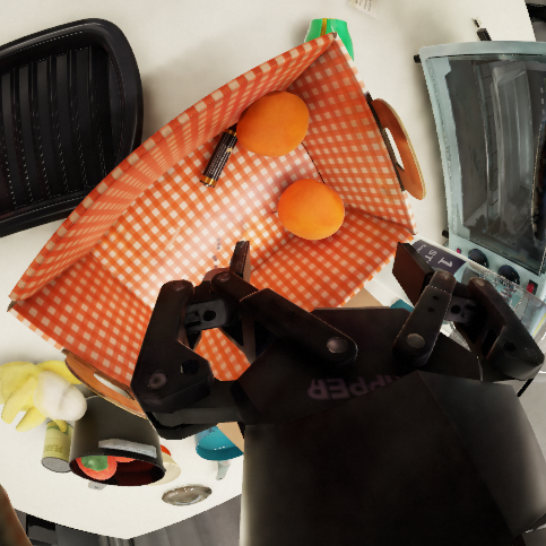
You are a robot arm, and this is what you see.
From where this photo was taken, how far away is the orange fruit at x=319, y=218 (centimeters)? 22.4 centimeters
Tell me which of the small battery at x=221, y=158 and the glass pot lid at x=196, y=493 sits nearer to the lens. the small battery
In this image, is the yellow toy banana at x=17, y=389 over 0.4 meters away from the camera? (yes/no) no
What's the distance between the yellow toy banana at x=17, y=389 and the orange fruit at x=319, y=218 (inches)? 13.1 inches
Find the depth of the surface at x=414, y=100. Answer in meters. 0.282 meters
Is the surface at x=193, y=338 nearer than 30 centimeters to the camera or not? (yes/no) yes
